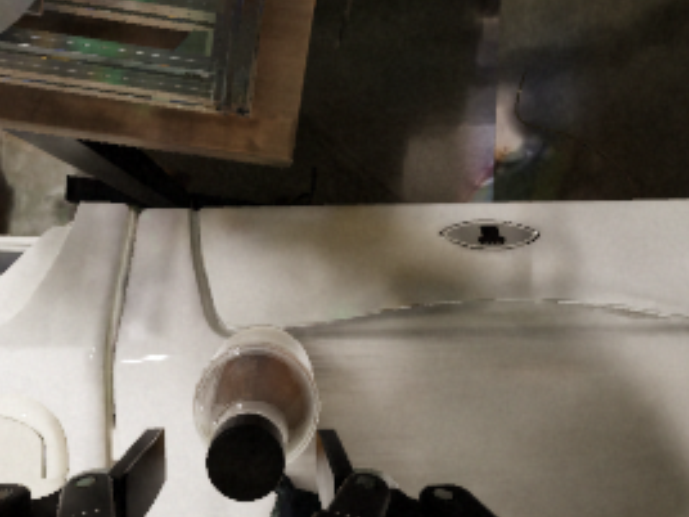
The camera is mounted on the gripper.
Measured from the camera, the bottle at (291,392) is 17 centimeters away.
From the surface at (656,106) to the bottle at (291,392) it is 165 centimeters.
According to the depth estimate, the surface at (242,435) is 13 centimeters from the camera.
